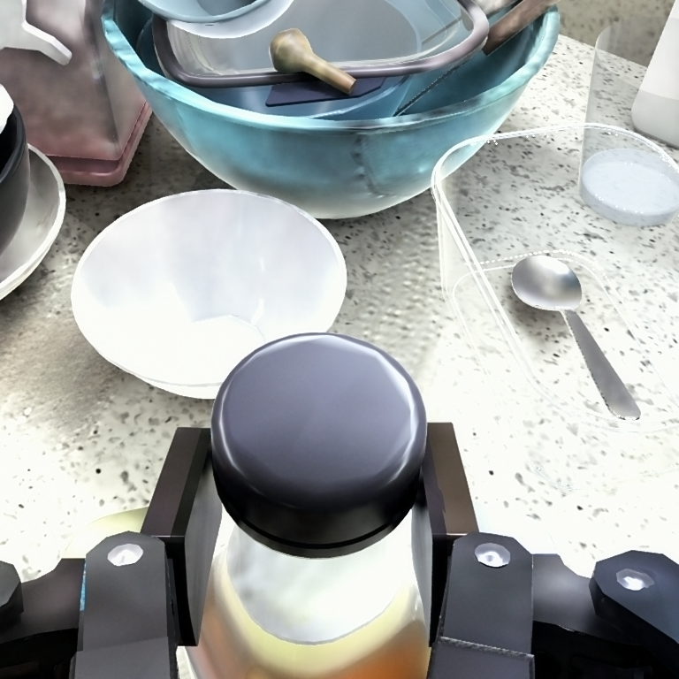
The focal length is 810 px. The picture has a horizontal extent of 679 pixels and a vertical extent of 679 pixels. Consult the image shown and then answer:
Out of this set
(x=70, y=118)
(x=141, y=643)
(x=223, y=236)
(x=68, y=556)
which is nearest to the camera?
(x=141, y=643)

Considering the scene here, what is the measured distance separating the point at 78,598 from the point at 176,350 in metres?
0.32

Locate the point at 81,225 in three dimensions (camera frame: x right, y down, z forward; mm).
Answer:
(-159, -70, 498)

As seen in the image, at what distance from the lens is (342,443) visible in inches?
5.35

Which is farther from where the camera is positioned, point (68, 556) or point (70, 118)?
point (70, 118)

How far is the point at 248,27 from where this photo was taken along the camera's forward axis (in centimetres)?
43.9

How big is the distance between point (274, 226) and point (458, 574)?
0.34 meters

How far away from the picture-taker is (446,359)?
0.43 metres

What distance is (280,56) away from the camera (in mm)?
419

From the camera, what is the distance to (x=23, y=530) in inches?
14.37

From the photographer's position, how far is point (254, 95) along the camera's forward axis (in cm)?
54.9

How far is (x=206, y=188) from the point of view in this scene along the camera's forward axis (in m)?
0.52

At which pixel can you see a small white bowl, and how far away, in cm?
[191, 271], 44.1 cm

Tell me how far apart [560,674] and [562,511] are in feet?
0.91

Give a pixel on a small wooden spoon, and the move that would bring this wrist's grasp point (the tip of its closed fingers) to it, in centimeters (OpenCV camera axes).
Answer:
(281,50), offset (-2.6, -17.4, 25.7)

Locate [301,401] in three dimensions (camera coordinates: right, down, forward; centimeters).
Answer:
(-0.7, 1.1, 14.2)

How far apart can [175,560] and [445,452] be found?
0.05m

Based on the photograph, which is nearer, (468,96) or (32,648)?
(32,648)

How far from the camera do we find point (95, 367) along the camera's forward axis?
1.400 ft
